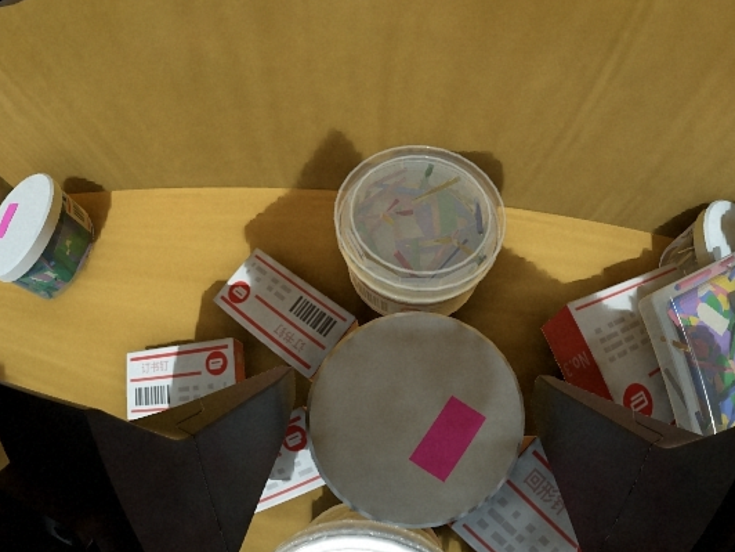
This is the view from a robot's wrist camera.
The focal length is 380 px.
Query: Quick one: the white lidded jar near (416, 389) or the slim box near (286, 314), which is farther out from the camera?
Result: The slim box.
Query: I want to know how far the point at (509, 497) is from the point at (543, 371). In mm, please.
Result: 57 mm.
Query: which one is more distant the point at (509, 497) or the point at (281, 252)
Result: The point at (281, 252).
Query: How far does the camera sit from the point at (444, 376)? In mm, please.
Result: 95 mm.
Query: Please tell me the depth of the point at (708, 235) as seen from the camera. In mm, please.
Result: 110 mm.
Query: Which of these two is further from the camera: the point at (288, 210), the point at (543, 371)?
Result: The point at (288, 210).
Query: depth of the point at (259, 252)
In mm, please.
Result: 148 mm.
